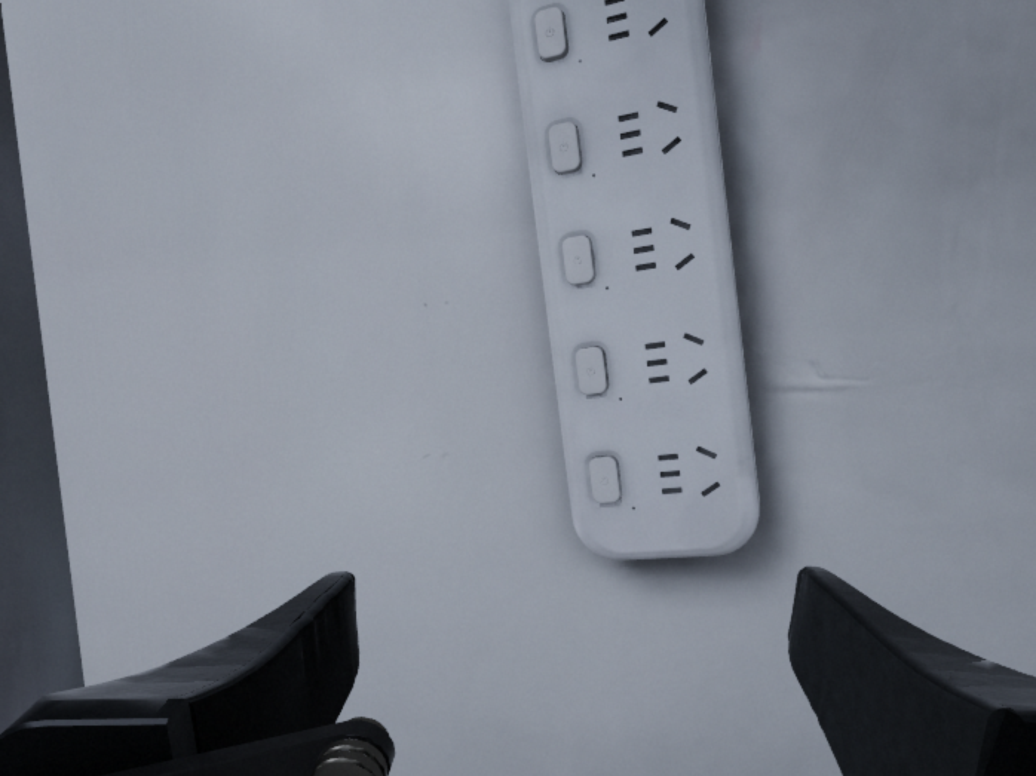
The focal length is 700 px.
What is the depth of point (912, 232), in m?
0.257
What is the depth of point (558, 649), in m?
0.307
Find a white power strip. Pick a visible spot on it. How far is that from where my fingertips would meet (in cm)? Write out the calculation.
Where the fingertips would meet: at (575, 616), depth ≈ 15.9 cm
White power strip: at (634, 134), depth ≈ 25.6 cm
Ahead = object depth - fingertip depth = 25.6 - 15.9 = 9.7 cm
Right of the fingertips ≈ 2.2 cm
Down from the fingertips ≈ -14.8 cm
Total distance = sqrt(ahead^2 + right^2 + down^2) = sqrt(9.7^2 + 2.2^2 + (-14.8)^2) = 17.8 cm
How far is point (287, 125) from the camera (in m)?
0.322
